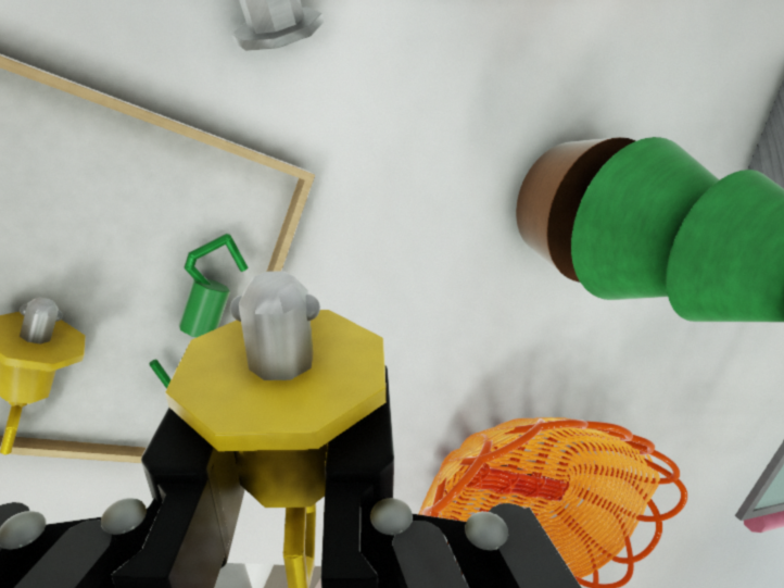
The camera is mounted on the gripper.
For this frame, decide whether the end effector is aligned with the hook located at 211,292 to within 0.04 meters. True or false?
Answer: false
Q: how far are the fingertips from the tree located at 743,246 (meters)? Reply in plain English.
Answer: I'd put it at 0.152 meters.
Would the gripper have to move left or right to meet the orange basket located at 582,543? Reply in plain English.
Answer: It's right for the orange basket.
Quick check: fingertips to the orange basket, along the approach axis, how far (meters)? Reply in plain English.
Answer: 0.156 meters in the pointing direction.
